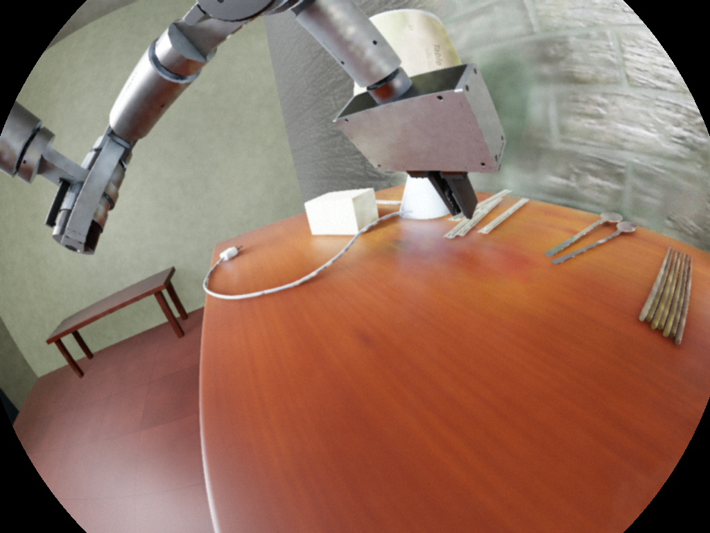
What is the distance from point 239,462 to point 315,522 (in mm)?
57

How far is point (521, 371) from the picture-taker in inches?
5.07

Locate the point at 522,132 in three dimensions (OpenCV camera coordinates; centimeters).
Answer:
(34.1, -27.3, 40.5)

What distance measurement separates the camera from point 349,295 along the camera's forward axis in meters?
0.254

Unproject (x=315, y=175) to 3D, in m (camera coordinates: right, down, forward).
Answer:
(-0.260, -0.591, 1.619)

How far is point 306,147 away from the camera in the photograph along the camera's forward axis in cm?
158.0

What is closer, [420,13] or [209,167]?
[420,13]

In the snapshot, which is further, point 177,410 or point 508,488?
point 177,410

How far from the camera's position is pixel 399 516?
75mm

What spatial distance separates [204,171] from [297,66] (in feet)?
3.404

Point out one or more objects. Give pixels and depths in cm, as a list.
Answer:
- small white lamp cable (225, 255): 43.4 cm
- small box (354, 210): 39.4 cm
- long steel spoon (623, 227): 24.1 cm

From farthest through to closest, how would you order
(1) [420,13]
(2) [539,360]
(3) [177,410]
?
(3) [177,410] → (1) [420,13] → (2) [539,360]

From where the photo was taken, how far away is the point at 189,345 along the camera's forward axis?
1.481 meters

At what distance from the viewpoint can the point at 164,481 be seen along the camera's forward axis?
23.62 inches

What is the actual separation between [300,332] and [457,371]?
5.12 inches

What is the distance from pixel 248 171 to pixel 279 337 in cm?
196.7

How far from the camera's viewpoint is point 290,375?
0.169 meters

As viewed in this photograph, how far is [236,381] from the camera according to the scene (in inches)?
6.68
